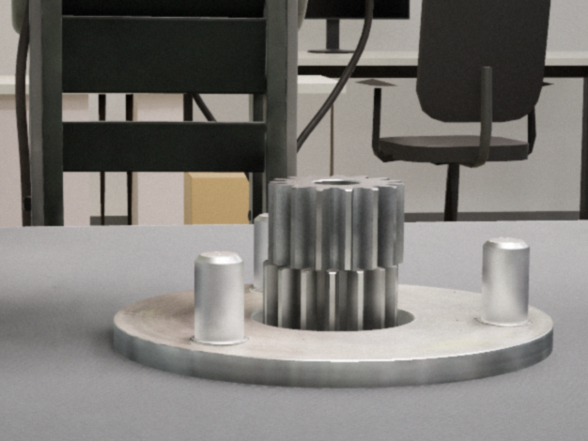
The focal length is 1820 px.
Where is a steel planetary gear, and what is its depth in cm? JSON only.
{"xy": [351, 212], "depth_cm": 54.6}
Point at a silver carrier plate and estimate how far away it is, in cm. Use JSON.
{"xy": [473, 347], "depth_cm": 52.2}
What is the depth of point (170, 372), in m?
0.524
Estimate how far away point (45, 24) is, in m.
1.116
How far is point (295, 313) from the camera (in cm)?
55.8
